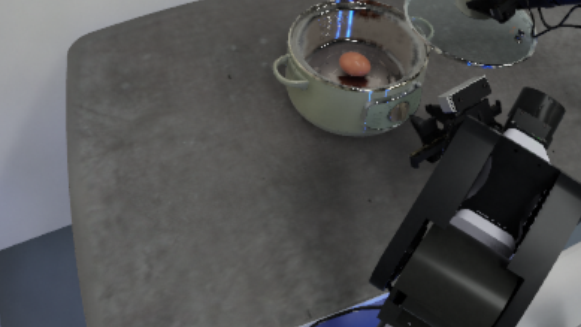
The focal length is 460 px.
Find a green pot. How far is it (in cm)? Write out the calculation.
Position in the image: (392, 100)
Edges: (282, 55), (424, 78)
Size in the image = √((424 − 282)² + (78 − 55)²) = 144 px
Real size ≈ 23.4 cm
Distance from the camera = focal length × real size ÷ size in the image = 460 × 23.4 ÷ 144 = 74.8 cm
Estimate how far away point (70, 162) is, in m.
0.716
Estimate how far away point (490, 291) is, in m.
0.237
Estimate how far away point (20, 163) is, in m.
1.086
